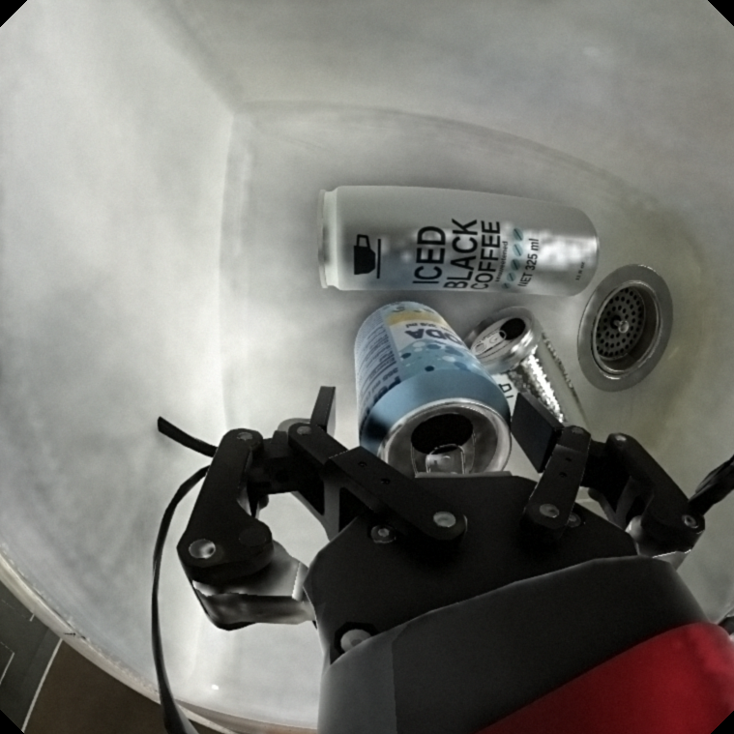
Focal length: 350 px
**Let me know the depth of the sink strainer located at (619, 334). Use a full sentence.**
Seen from the camera, the sink strainer located at (619, 334) lies at a depth of 263 mm.

**In this image, which is closer: the silver can located at (368, 247) or point (65, 426)? Use a full sentence.**
Comparing the silver can located at (368, 247) with point (65, 426), the nearer to the camera is point (65, 426).

**Can you estimate how far point (77, 498) is from point (242, 281)? Tell me briefly.**
The distance separating point (242, 281) and point (77, 498) is roughly 172 mm.

**So how far away from us is point (680, 401) in this picture? Use a full sentence.**
As far as I can tell, point (680, 401) is 257 mm from the camera.

**Say which is more distant from the camera: point (77, 498) or point (392, 72). Use a full sentence.**
Between point (392, 72) and point (77, 498), the one that lies farther from the camera is point (392, 72).

**Is it the case that point (257, 191) lies farther from the camera than point (634, 308)? Answer yes or no.**
no

**Give the depth of point (242, 281) relative to the camera. Use a full sentence.**
As far as I can tell, point (242, 281) is 211 mm from the camera.

**Between the sink strainer located at (619, 334) and point (392, 72), what's the distance? Reply in plain English.**
Straight-line distance, the sink strainer located at (619, 334) to point (392, 72): 288 mm.

